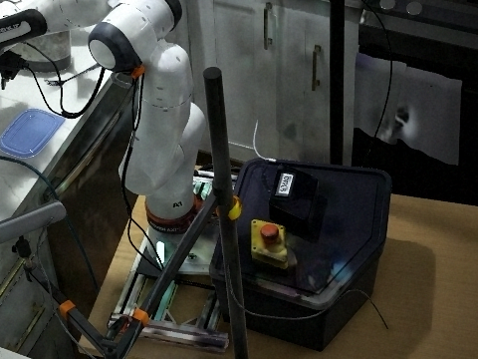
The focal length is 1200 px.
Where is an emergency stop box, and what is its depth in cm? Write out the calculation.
Location: (267, 260)
Endpoints: (267, 222), (270, 272)
Size in the image = sqrt((270 - 267)**2 + (272 - 222)**2) = 50 px
True size ~ 10.8 cm
Depth = focal length * true size / size in the image = 1200 * 10.8 / 50 = 259.2 cm
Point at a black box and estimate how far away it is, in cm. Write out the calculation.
Location: (302, 186)
Endpoints: (271, 193), (315, 205)
Size in the image = sqrt((315 - 271)**2 + (205 - 193)**2) = 46 px
True size ~ 10.2 cm
Depth = focal length * true size / size in the image = 1200 * 10.2 / 46 = 266.1 cm
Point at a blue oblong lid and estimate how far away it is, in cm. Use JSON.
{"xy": [43, 128], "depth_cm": 295.9}
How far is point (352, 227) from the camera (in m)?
2.640
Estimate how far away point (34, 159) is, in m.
2.893
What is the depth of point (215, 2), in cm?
346.8
